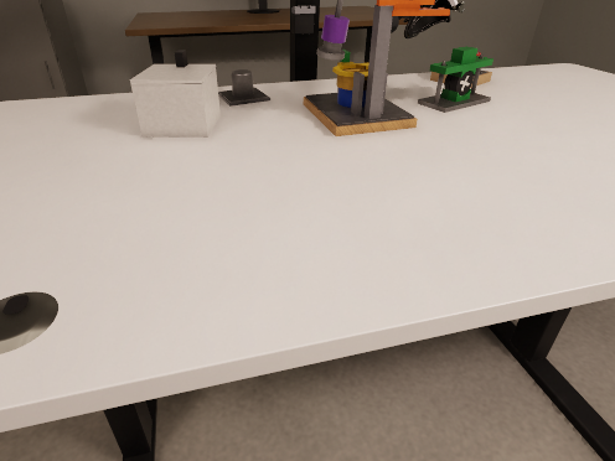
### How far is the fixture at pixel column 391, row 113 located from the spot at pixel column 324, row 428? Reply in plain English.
Roughly 30.6 inches.

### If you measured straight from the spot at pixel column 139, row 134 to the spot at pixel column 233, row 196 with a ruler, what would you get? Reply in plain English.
About 11.2 inches.

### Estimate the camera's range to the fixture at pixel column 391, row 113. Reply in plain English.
Somewhere near 27.7 inches.

